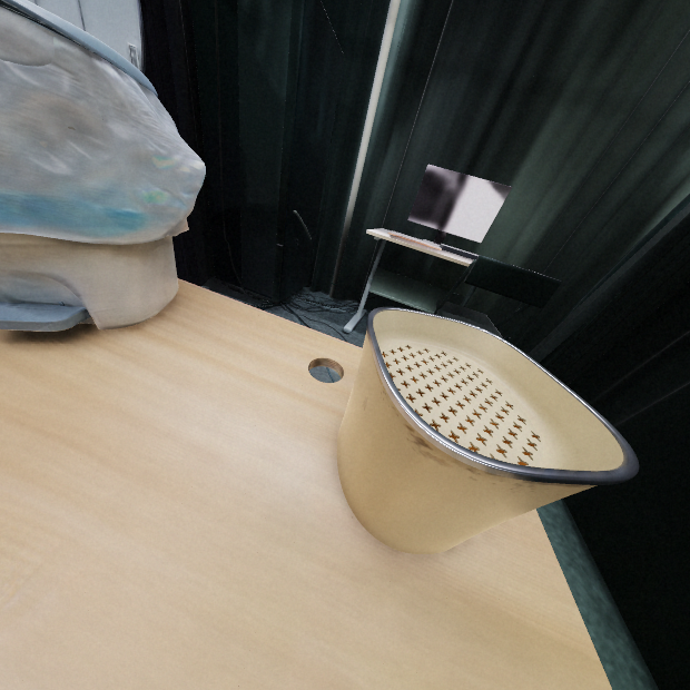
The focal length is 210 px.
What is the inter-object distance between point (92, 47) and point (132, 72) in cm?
4.6

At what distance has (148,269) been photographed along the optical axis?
10.59 inches

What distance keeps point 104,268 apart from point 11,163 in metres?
0.086

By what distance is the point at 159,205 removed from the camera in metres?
0.238

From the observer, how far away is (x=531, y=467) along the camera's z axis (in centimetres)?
8.1

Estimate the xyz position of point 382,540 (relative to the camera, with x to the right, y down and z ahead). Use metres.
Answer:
(0.030, 0.141, 0.153)

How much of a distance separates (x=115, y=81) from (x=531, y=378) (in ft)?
1.370

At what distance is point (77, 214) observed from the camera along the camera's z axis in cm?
18.8

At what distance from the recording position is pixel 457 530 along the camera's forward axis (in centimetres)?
12.6

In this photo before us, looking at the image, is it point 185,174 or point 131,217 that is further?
point 185,174

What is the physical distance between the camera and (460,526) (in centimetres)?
12.2

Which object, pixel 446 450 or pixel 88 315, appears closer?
pixel 446 450

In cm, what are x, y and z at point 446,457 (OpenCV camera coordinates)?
(4.3, 4.6, 8.5)

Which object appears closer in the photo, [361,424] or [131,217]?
[361,424]

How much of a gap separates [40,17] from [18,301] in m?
0.231

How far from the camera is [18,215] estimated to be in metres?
0.173

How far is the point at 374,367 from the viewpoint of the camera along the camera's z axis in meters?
0.124
